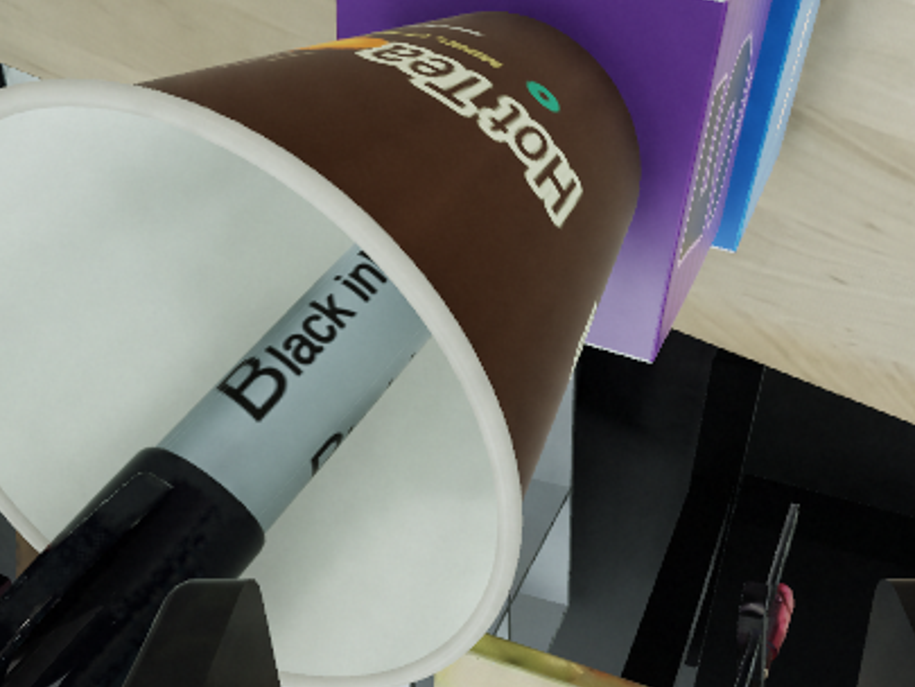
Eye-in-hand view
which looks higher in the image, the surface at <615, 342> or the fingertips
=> the surface at <615, 342>
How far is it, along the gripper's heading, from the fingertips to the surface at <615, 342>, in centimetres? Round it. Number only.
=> 13
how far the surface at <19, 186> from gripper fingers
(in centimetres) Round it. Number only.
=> 10
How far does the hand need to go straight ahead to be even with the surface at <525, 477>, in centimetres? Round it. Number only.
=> 3
